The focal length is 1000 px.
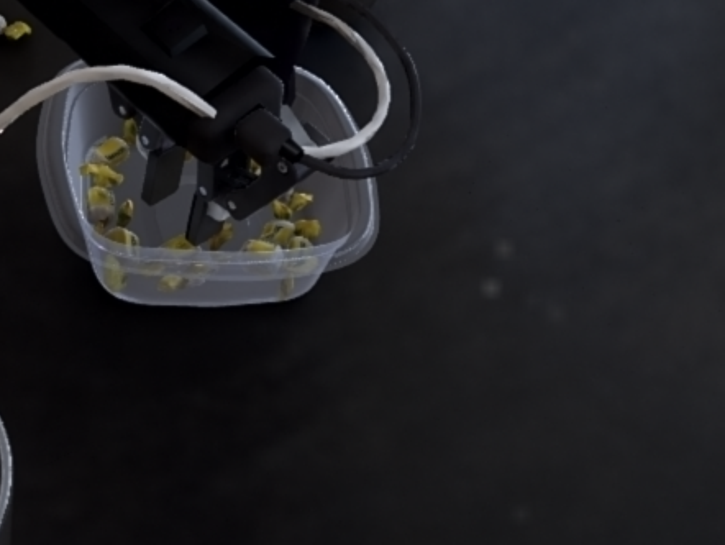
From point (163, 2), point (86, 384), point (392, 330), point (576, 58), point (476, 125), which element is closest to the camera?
point (163, 2)

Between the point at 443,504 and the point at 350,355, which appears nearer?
the point at 443,504

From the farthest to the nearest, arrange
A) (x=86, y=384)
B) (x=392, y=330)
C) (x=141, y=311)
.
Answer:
(x=392, y=330)
(x=141, y=311)
(x=86, y=384)

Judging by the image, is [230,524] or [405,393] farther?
[405,393]

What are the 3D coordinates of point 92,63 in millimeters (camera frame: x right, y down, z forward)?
(-89, -69, 326)

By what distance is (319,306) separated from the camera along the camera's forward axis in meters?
0.55

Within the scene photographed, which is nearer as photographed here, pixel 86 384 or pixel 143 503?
pixel 143 503

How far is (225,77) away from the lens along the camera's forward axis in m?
0.32

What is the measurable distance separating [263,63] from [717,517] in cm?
35.6

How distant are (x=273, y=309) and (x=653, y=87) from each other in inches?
15.43

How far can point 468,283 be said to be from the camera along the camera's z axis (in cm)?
59.1

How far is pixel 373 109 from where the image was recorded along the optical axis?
0.67m

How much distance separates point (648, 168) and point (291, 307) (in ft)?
0.99

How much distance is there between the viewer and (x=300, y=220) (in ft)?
1.88

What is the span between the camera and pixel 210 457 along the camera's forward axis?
0.47 metres

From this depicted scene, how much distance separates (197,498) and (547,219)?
30.4cm

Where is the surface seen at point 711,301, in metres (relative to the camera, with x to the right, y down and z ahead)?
(0.214, 0.018, 0.640)

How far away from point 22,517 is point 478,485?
0.22 m

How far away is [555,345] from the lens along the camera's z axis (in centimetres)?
57.9

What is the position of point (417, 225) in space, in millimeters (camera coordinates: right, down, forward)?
(33, -28, 609)

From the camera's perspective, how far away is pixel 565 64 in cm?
76.4

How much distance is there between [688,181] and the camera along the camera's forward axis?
713 millimetres

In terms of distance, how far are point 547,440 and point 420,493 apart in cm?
8.3
